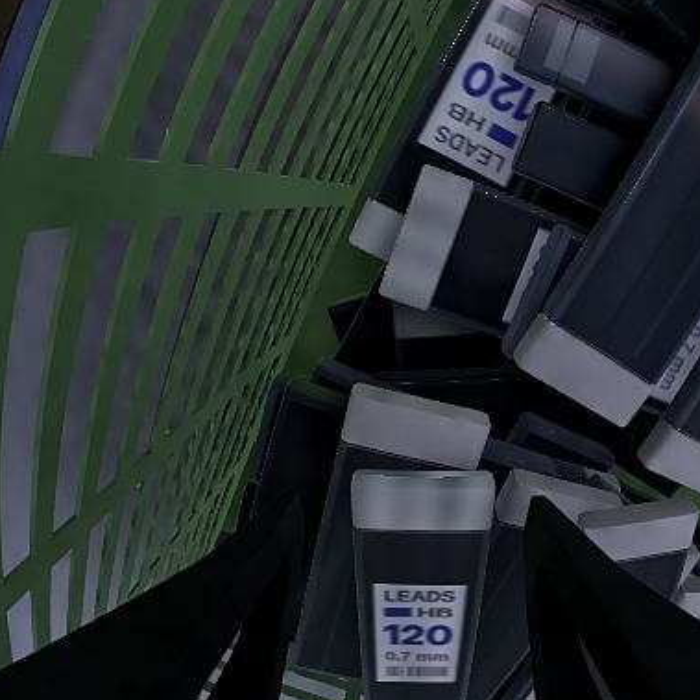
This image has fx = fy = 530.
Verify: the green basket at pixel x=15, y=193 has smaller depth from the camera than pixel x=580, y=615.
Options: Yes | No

Yes

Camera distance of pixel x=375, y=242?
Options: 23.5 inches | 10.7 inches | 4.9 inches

4.9 inches

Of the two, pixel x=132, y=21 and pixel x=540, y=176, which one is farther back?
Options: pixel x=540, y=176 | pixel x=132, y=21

pixel x=132, y=21

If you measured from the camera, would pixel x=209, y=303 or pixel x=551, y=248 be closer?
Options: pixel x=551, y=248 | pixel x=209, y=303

pixel x=551, y=248

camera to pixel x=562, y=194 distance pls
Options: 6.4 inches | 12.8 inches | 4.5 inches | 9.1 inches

4.5 inches

